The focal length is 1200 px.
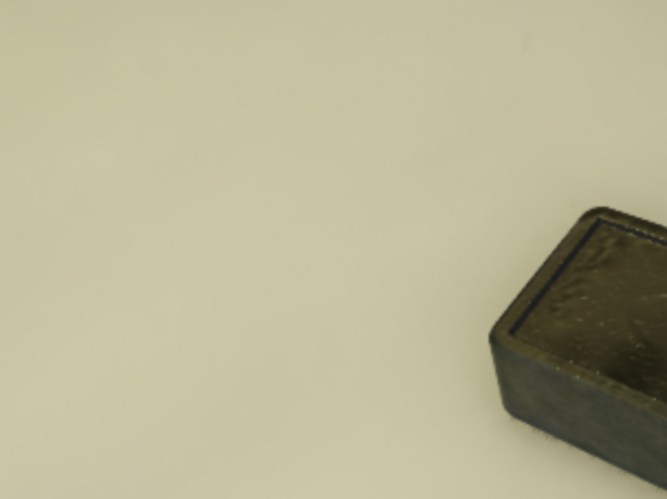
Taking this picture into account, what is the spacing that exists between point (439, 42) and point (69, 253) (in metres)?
0.14

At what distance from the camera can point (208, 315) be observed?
34.1 centimetres

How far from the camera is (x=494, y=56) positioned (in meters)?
0.39

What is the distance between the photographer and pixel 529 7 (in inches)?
16.00

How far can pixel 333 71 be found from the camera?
1.333 ft

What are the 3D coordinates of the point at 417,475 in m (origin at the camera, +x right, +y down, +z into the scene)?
(0.020, 0.054, 0.289)

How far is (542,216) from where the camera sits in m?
0.34

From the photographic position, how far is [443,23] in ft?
1.35

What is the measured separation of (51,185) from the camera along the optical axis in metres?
0.40

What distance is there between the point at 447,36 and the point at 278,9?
7.0cm

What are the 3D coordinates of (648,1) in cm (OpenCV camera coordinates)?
(10.5, -8.3, 39.4)

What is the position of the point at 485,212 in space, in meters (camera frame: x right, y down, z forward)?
(0.044, -0.011, 0.344)

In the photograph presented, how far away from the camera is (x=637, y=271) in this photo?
0.28 m

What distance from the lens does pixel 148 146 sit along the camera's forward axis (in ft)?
1.31
